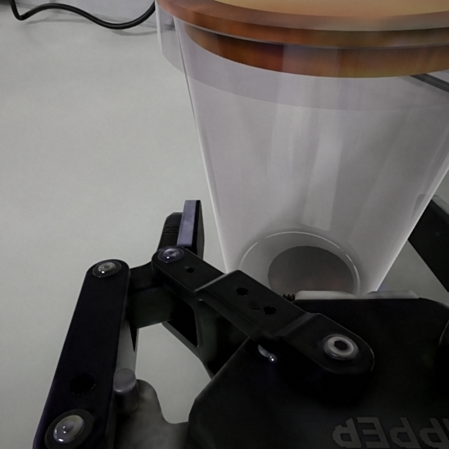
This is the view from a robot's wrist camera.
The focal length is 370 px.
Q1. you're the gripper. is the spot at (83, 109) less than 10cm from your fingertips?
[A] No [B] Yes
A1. [A]

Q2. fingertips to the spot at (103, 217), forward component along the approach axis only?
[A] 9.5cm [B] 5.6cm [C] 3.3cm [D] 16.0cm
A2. [B]

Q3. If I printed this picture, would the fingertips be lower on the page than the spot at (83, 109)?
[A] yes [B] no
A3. [A]

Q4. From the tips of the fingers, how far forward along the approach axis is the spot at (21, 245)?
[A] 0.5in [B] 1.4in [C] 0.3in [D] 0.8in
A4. [B]

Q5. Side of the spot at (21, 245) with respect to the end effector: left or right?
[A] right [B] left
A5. [B]

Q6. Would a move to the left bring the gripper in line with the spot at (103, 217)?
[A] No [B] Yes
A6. [B]

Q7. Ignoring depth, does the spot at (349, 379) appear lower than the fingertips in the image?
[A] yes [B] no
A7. [A]

